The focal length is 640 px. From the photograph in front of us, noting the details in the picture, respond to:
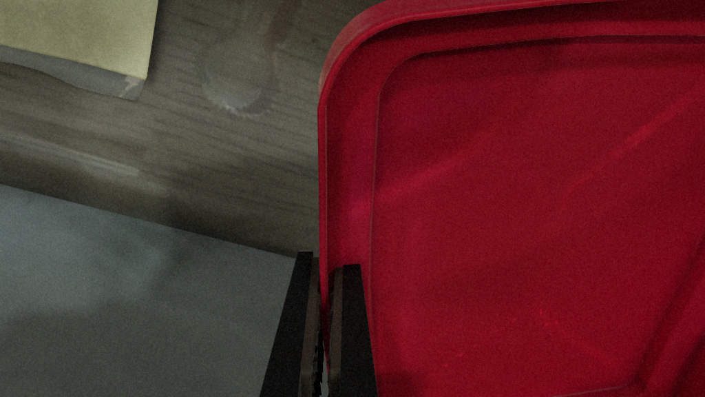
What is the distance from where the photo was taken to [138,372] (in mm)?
387

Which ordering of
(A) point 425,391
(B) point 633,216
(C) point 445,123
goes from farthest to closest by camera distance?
(A) point 425,391 > (B) point 633,216 > (C) point 445,123

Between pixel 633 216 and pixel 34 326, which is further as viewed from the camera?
pixel 34 326

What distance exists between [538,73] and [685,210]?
6.6cm

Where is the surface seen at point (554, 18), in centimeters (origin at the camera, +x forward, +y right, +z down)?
(12.6, 4.0, -3.6)

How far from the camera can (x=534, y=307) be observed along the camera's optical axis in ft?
0.62

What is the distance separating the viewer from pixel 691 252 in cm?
18.2

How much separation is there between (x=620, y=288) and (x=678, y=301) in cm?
1.9

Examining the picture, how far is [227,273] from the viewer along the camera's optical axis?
483 mm

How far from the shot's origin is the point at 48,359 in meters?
0.37

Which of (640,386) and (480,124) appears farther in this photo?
(640,386)

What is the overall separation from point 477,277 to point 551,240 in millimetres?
23

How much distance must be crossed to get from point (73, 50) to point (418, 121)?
339 mm

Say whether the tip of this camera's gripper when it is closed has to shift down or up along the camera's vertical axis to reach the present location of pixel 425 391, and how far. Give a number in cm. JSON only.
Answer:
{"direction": "down", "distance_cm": 3.8}

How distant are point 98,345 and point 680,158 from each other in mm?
346

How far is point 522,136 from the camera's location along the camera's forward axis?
5.93 inches

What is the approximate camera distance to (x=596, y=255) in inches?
7.04

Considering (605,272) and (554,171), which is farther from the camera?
(605,272)

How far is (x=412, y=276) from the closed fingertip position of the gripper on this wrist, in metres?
0.02

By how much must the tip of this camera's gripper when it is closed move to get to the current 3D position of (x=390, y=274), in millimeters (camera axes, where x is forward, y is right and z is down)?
(1, 17, -5)

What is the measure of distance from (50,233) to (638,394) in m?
0.38

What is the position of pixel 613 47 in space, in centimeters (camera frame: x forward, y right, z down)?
(13.9, 5.7, -3.3)

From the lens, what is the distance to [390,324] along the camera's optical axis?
0.19m

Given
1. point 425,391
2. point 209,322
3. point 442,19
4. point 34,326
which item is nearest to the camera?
point 442,19

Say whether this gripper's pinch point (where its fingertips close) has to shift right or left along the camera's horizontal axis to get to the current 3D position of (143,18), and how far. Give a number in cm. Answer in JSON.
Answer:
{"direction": "left", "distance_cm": 12.4}

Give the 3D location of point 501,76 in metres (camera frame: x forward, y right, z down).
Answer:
(0.140, 0.033, -0.027)

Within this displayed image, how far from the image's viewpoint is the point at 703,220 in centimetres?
17.5
